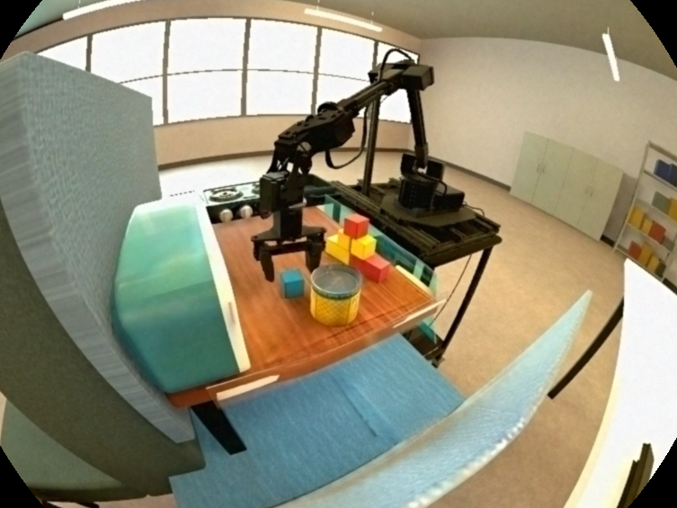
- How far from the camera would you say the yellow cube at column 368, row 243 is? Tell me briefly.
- About 16.4 inches.
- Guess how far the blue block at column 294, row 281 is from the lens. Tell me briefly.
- Roughly 14.5 inches from the viewpoint.
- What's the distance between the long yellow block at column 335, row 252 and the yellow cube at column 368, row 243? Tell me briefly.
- Approximately 3.1 inches.
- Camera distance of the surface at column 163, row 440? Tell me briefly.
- 9.3 inches or so.
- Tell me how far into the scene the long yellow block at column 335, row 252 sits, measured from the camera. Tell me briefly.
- Close to 18.7 inches.
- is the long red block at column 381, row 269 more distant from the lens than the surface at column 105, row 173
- yep
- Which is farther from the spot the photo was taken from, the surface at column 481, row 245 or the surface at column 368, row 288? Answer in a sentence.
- The surface at column 481, row 245 is the more distant one.
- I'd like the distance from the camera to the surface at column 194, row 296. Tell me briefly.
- Around 6.8 inches.
